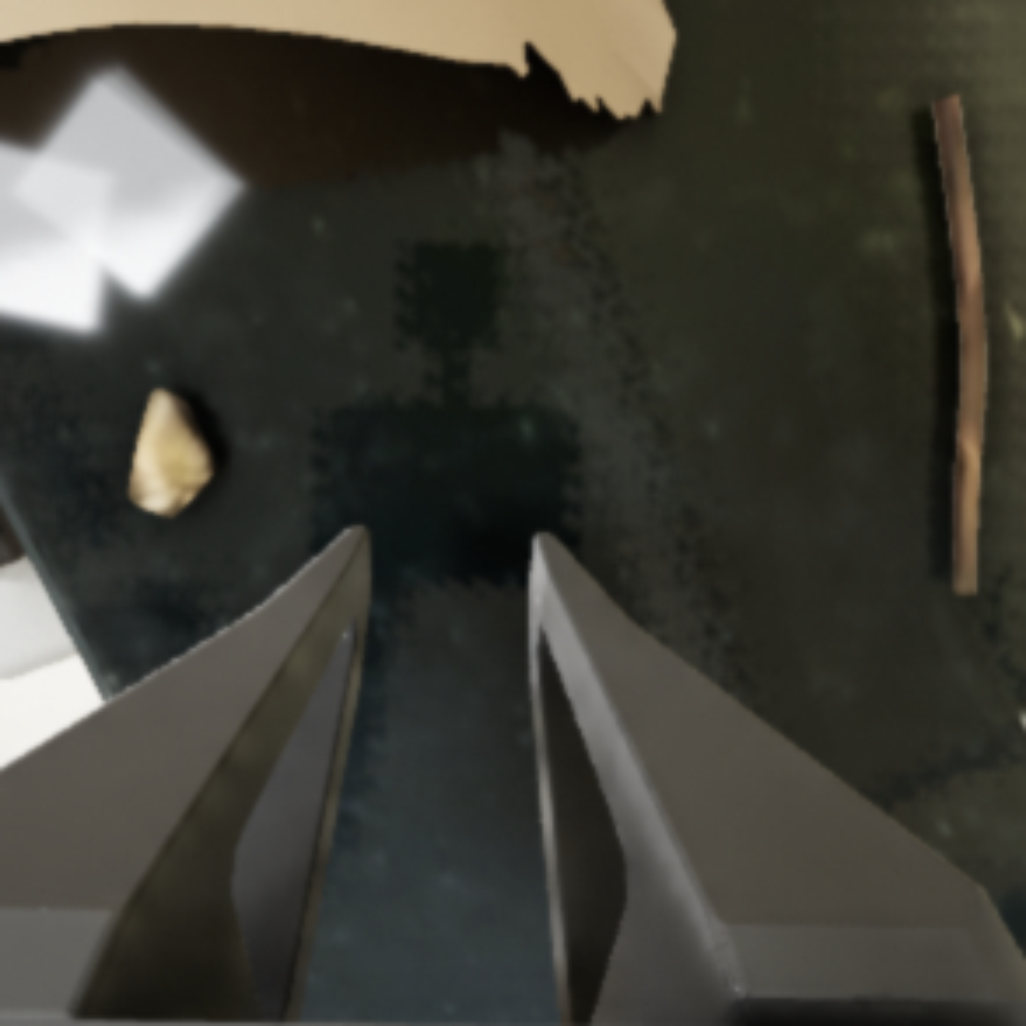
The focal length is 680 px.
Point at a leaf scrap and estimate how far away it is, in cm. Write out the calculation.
Pixel: (162, 470)
Endpoints: (161, 514), (188, 403)
Span in the image = √((188 − 161)² + (514 − 403)²) = 114 px
Actual span ≈ 2.4 cm
Depth = focal length × actual span ÷ span in the image = 680 × 2.4 ÷ 114 = 14.3 cm
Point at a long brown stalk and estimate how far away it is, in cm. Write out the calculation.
Pixel: (975, 348)
Endpoints: (953, 94), (975, 594)
Span in the image = √((975 − 953)² + (594 − 94)²) = 500 px
Actual span ≈ 10.4 cm
Depth = focal length × actual span ÷ span in the image = 680 × 10.4 ÷ 500 = 14.1 cm
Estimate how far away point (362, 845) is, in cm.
16.1
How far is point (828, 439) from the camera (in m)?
0.15
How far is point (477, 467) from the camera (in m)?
0.15
